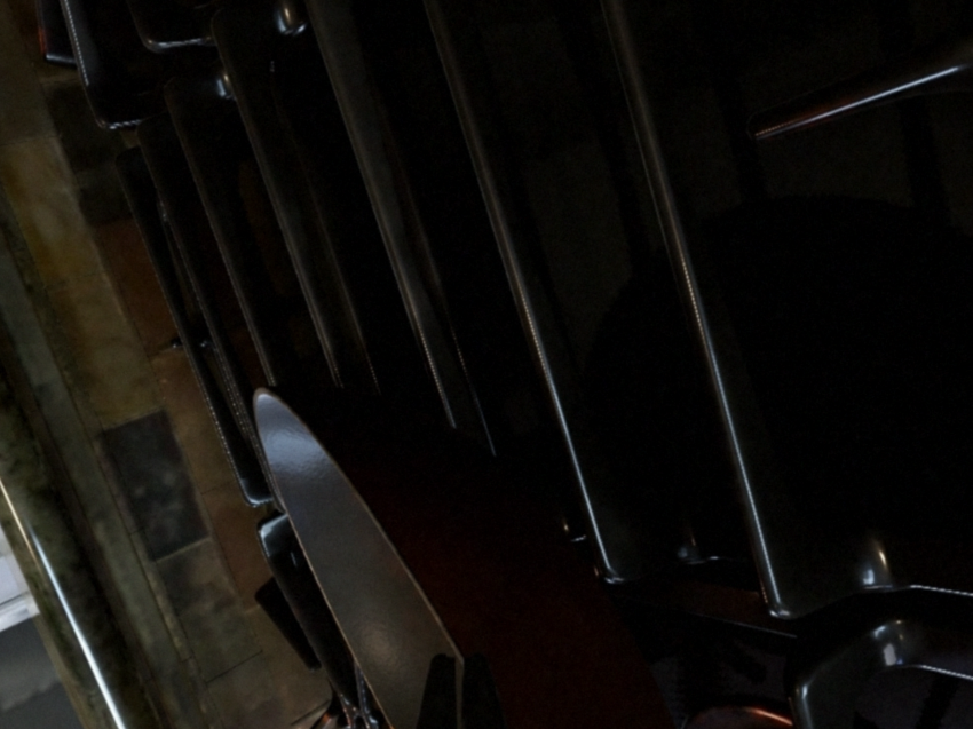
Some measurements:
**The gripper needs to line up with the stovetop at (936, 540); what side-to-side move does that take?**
Right: 10.2 cm

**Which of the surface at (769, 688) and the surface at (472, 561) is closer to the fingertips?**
The surface at (472, 561)

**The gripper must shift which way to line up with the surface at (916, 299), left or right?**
Right

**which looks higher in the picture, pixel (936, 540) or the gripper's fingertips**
Pixel (936, 540)

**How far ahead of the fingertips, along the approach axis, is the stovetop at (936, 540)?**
5.7 cm

